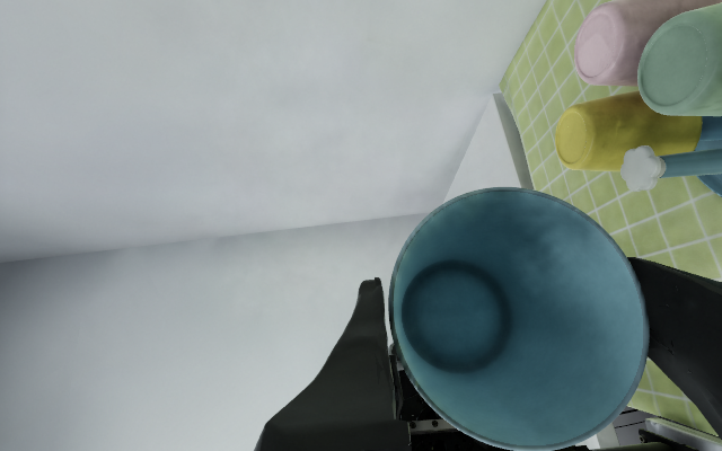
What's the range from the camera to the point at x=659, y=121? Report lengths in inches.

11.5

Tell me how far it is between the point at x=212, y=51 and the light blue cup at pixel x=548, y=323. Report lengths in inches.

24.8

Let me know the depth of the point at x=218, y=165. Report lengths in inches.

39.3

